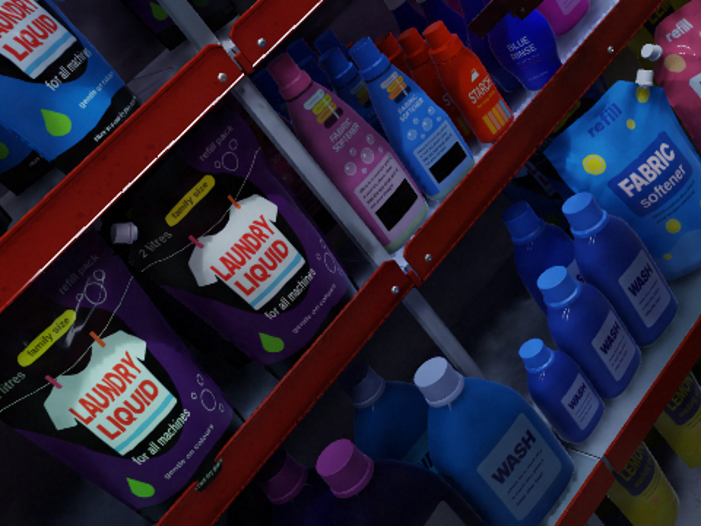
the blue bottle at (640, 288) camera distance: 115.0 cm
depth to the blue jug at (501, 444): 101.8 cm
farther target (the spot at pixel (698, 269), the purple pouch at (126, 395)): The spot at pixel (698, 269)
